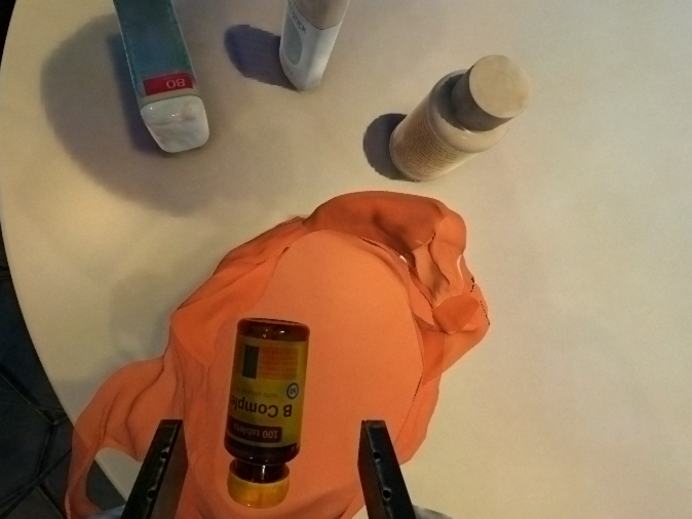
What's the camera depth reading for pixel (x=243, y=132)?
27.3 centimeters
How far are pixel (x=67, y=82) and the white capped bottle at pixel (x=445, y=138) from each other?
28.3 centimeters
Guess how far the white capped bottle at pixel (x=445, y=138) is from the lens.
24.2 centimeters
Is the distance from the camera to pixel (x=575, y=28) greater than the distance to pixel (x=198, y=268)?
Yes
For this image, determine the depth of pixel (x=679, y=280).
37.5 centimeters
